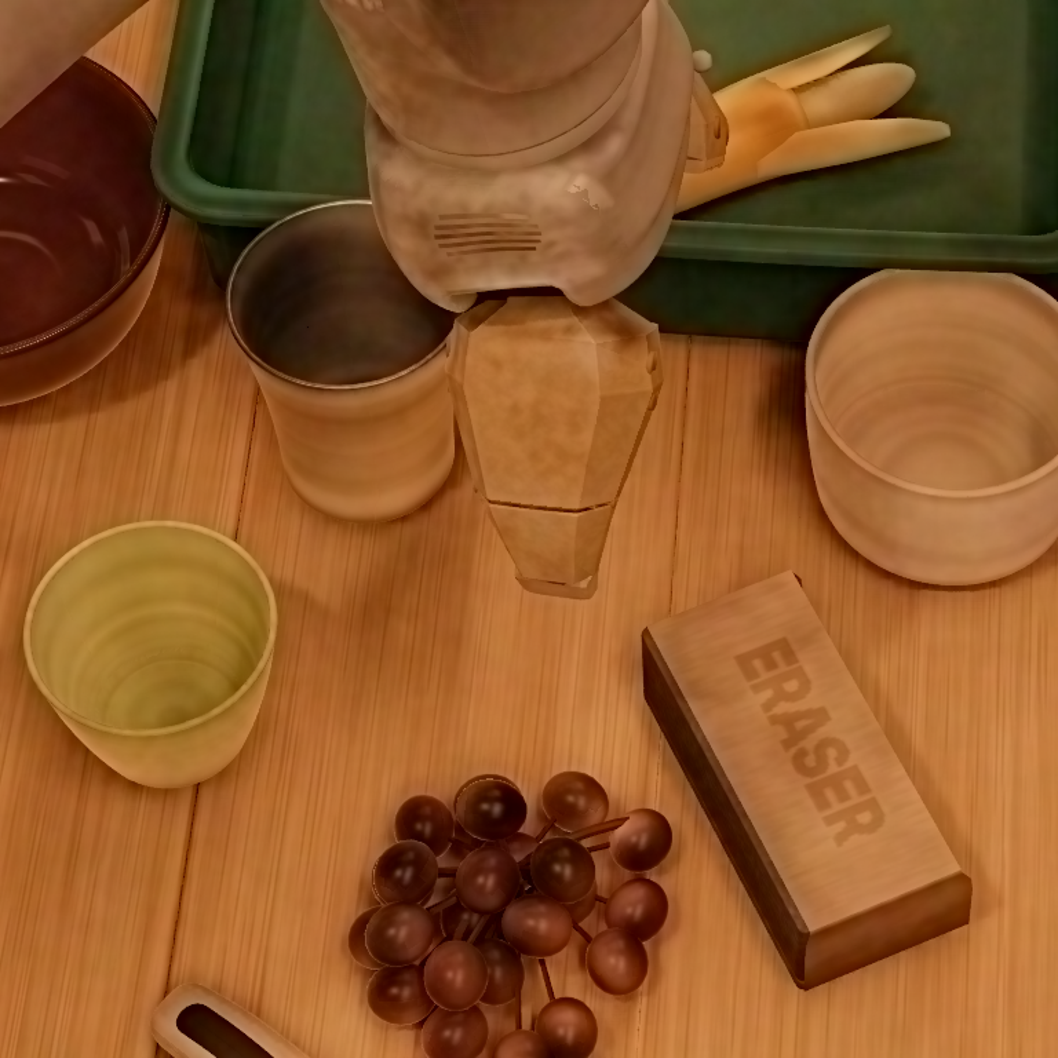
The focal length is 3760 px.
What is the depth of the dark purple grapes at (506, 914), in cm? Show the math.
Real size ≈ 9.8 cm
Endpoints: (359, 914), (668, 914)
Size in pixels = 668 - 359 = 309 px
Distance from the camera = focal length · real size / size in pixels = 3760 · 9.8 / 309 = 119.2 cm
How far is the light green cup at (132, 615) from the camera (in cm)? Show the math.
Real size ≈ 8.3 cm
Endpoints: (68, 551), (249, 731)
Size in pixels = √((249 - 68)² + (731 - 551)²) = 255 px
Distance from the camera = focal length · real size / size in pixels = 3760 · 8.3 / 255 = 122.4 cm
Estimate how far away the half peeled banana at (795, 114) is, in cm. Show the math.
Real size ≈ 4.0 cm
Endpoints: (782, 64), (811, 169)
Size in pixels = √((811 - 782)² + (169 - 64)²) = 109 px
Distance from the camera = focal length · real size / size in pixels = 3760 · 4.0 / 109 = 138.0 cm
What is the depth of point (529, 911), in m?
1.176
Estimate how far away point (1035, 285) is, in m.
1.262
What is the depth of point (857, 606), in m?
1.275
